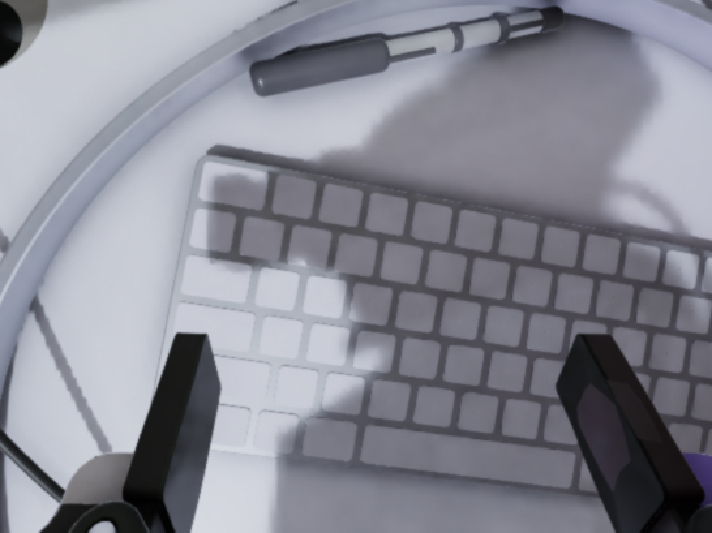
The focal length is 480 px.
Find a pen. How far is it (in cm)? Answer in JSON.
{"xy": [357, 54], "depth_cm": 19.1}
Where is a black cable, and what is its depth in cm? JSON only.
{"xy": [55, 489], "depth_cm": 16.1}
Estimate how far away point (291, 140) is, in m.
0.20
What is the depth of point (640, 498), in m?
0.09
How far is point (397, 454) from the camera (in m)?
0.19
